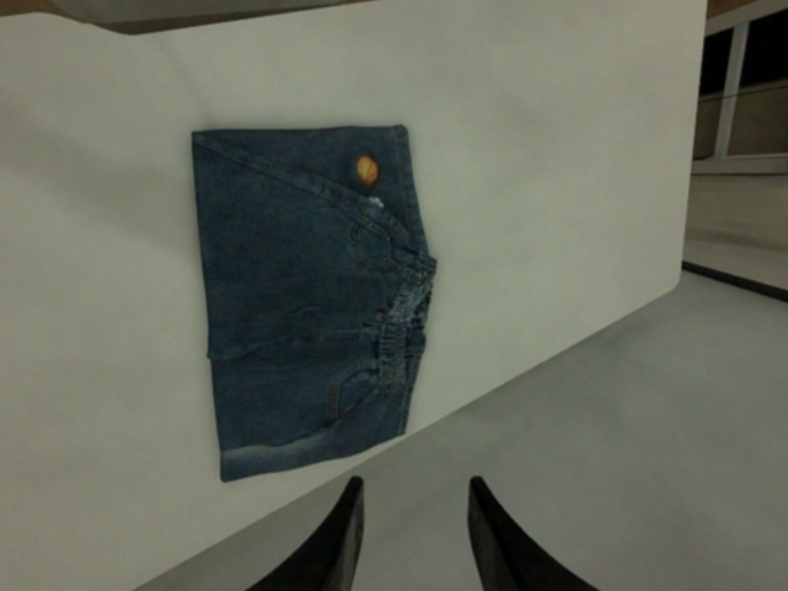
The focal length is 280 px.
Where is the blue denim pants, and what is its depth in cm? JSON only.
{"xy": [342, 209], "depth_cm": 30.9}
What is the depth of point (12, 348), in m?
0.269
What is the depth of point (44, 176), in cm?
24.6
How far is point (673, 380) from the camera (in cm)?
49.2
